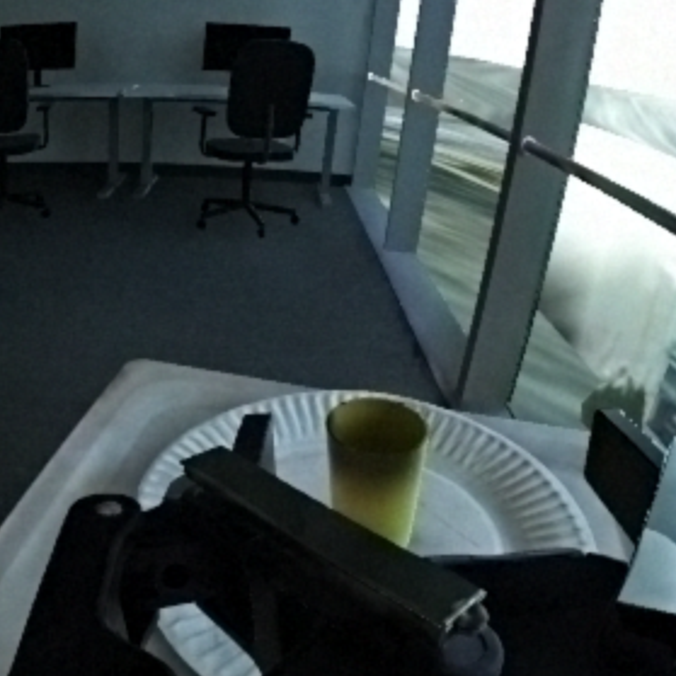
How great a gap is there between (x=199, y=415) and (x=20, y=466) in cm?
148.1

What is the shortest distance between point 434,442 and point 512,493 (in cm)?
5.7

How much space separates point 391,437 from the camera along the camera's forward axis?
11.11 inches

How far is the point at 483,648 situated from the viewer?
6.9 cm

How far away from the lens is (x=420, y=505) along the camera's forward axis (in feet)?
1.032

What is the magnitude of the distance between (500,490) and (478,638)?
0.871ft

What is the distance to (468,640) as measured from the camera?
0.070 m

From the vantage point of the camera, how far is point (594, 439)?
15.4 cm

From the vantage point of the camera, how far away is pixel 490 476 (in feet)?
1.088

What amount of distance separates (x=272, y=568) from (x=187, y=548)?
26 mm

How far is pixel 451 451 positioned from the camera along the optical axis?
1.146ft

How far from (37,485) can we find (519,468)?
10.17 inches

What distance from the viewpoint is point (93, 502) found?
0.106m

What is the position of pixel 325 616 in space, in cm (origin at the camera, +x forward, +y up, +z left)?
(7.9, -3.8, 0.2)

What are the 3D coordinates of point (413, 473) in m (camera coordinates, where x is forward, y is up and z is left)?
(0.251, -0.056, -0.031)

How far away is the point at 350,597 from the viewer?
0.077 m

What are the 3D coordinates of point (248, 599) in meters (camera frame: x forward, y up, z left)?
(0.111, -0.050, 0.017)
